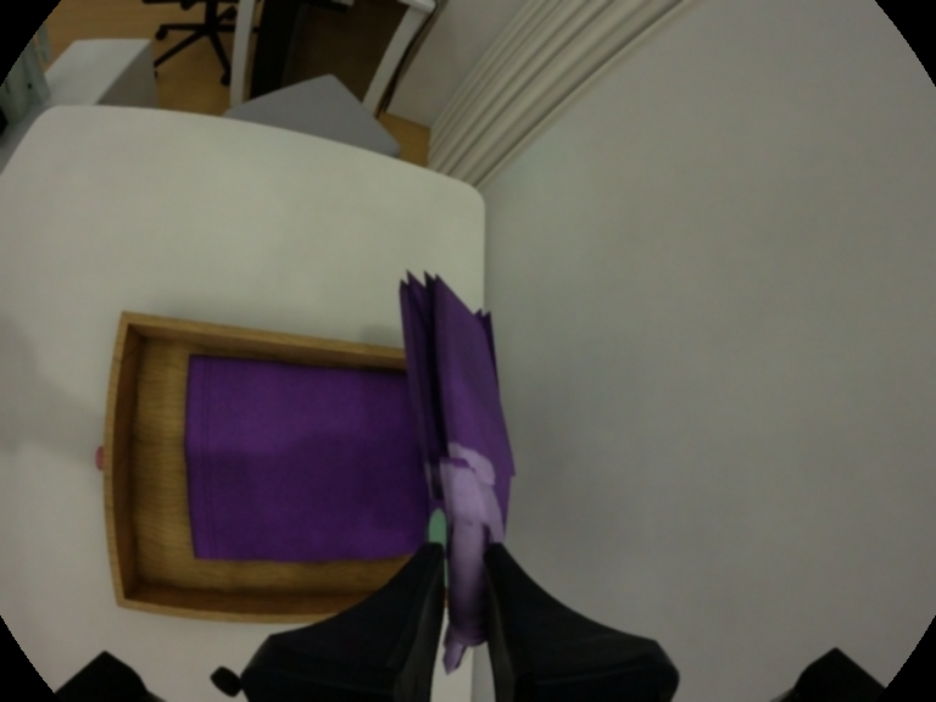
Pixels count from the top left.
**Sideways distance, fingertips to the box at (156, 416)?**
Left: 23.7 centimetres.

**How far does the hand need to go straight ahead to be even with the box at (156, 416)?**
Around 10.6 centimetres.

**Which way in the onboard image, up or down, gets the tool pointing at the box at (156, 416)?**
Up.

